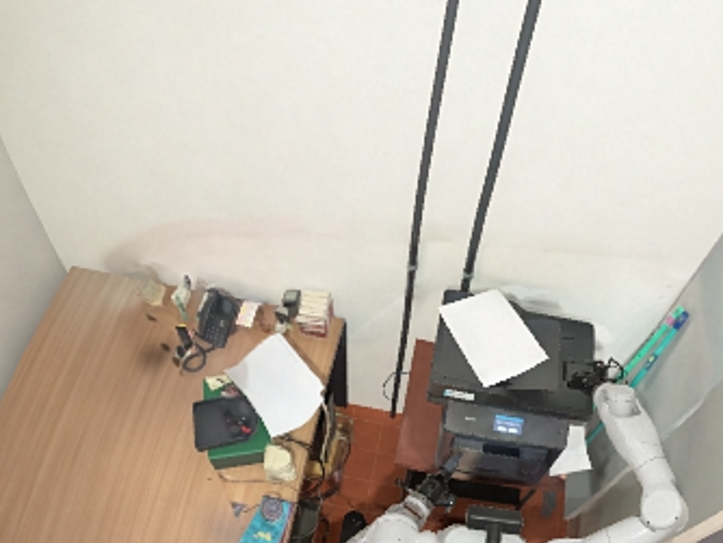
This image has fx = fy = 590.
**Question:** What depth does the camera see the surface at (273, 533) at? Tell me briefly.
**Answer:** Estimated at 1.71 meters.

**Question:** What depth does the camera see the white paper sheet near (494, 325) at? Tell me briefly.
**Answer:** Estimated at 1.70 meters.

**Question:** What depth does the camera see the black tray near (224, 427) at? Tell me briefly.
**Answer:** Estimated at 1.84 meters.

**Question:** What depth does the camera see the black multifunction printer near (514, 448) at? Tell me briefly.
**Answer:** Estimated at 1.64 meters.

